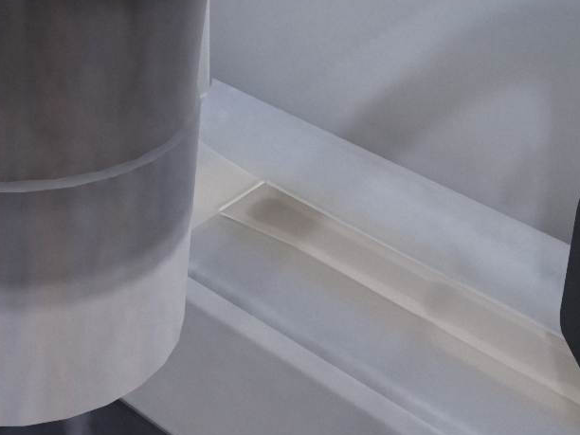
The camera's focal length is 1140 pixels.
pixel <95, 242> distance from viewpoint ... 0.06 m
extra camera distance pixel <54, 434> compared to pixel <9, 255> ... 0.39 m
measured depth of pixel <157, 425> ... 0.42 m
